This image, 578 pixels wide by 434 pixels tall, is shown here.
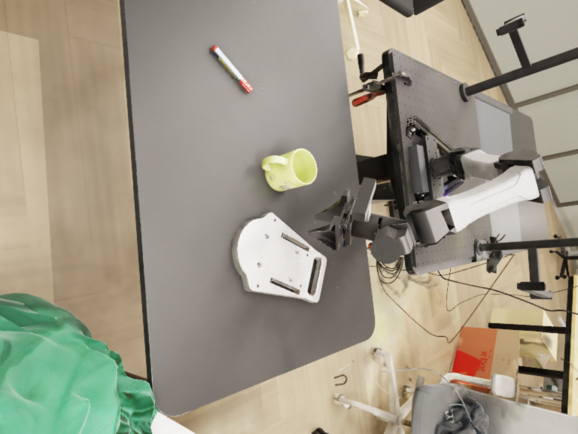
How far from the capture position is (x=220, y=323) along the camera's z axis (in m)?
0.818

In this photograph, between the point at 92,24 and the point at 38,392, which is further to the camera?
the point at 92,24

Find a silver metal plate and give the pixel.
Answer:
(260, 235)

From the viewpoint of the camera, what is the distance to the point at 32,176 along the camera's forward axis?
1282 mm

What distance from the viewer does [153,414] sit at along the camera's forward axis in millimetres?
707

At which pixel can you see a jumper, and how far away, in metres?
(463, 414), 1.901 metres

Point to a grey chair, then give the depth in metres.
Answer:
[427,400], 1.823 metres

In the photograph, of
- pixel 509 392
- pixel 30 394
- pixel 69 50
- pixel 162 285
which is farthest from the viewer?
pixel 509 392

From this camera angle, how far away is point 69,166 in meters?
1.361

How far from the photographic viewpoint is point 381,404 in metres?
2.375

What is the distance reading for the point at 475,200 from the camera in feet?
2.474

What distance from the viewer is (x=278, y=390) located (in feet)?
6.088

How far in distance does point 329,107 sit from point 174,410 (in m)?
0.870

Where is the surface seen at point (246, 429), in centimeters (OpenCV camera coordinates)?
(-18.5, 91.9, 171.2)

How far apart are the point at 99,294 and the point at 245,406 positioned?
2.648 ft

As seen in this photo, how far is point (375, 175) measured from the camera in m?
1.307

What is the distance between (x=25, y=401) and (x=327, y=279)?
722mm

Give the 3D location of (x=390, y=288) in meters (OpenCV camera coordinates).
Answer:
(0.666, 0.473, 2.596)

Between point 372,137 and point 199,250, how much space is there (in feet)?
6.931

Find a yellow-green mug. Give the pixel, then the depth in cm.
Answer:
[285, 168], 90.0 cm

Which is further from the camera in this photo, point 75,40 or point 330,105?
point 75,40
